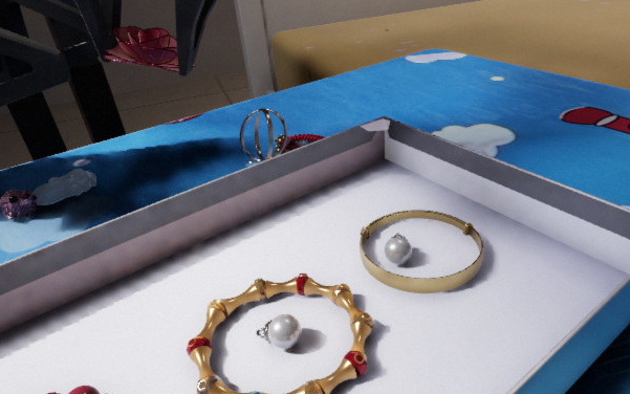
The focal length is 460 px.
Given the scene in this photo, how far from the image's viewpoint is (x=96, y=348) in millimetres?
200

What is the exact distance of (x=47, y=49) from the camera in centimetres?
24.0

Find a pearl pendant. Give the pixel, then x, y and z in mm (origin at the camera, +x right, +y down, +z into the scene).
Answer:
(289, 331), at (-10, 53, 181)

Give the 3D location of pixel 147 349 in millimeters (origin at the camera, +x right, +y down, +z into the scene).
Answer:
(-69, 63, 196)

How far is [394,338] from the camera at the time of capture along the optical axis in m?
0.185

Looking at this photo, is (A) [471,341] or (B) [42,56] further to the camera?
(B) [42,56]

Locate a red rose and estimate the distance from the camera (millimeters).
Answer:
(158, 40), 261 millimeters

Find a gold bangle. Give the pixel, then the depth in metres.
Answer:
[446, 285], 0.202 metres

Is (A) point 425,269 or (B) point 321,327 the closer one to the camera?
(B) point 321,327

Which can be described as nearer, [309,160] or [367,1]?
[309,160]

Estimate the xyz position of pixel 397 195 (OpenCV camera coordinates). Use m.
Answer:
(0.050, -0.001, 0.276)

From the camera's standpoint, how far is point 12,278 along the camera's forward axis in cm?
20.9

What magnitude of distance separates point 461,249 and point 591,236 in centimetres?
6.0

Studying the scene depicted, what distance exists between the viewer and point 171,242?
0.247m

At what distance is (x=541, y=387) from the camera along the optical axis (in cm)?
13.8

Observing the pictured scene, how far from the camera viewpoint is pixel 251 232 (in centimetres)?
26.0

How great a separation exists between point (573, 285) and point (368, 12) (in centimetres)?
153.9

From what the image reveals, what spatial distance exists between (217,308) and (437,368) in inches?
3.71

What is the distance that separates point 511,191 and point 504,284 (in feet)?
0.189

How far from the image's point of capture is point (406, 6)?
161.3 cm
